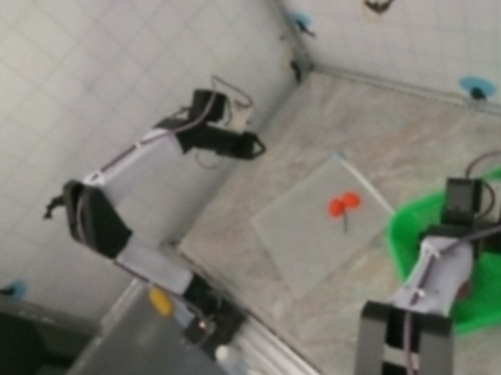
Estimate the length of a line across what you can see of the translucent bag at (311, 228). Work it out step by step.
True size ~ 30.9 cm
Edges: (273, 260), (370, 182)
Size in pixels = sqrt((370 - 273)**2 + (260 - 182)**2) = 124 px
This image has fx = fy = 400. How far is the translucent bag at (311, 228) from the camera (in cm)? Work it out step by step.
Depth = focal length * true size / size in pixels = 400 * 30.9 / 124 = 99.7 cm
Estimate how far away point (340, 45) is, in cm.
116.1
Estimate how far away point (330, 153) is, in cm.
109.5
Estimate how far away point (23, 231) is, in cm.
92.1
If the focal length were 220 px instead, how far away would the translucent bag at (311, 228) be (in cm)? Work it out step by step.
Depth = focal length * true size / size in pixels = 220 * 30.9 / 124 = 54.8 cm
